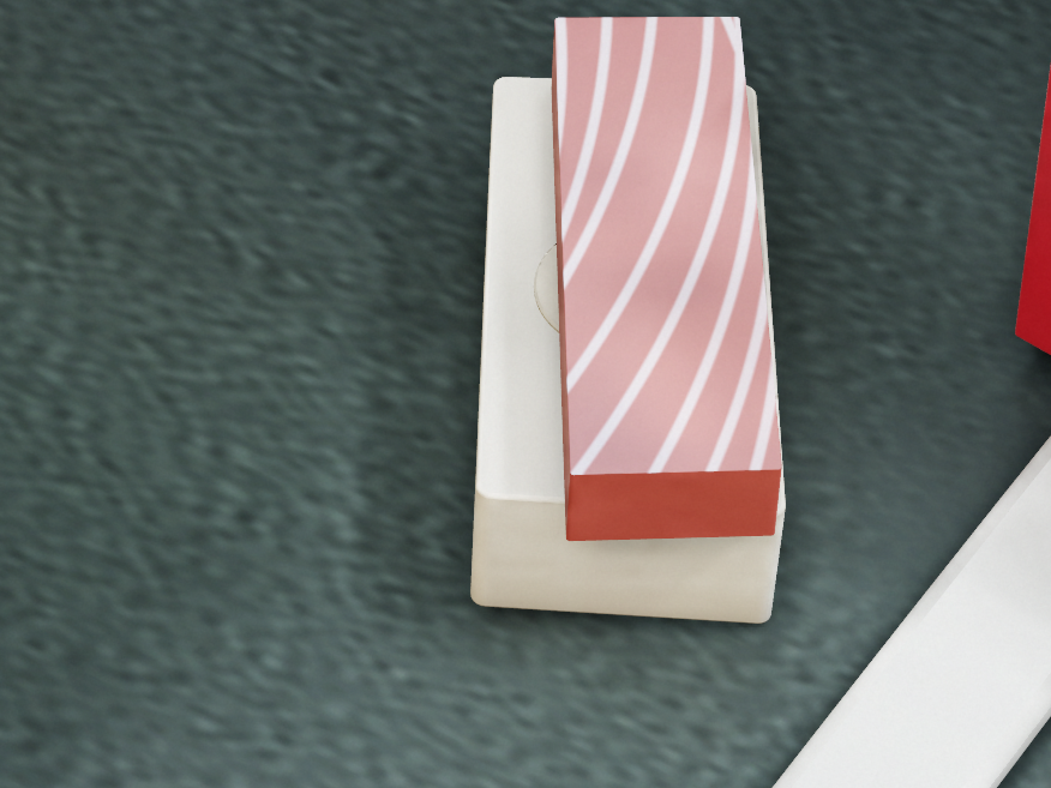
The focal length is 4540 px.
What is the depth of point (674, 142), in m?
0.565
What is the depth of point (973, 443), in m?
0.581
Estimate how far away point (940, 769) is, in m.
0.542
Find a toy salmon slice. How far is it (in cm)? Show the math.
Position in the image: (702, 437)
Opposite edges: (558, 280), (764, 273)
Span in the image = √((764 - 558)² + (280 - 273)²) = 206 px
True span ≈ 2.5 cm
Distance from the camera = focal length × true span / span in the image = 4540 × 2.5 / 206 = 55.1 cm
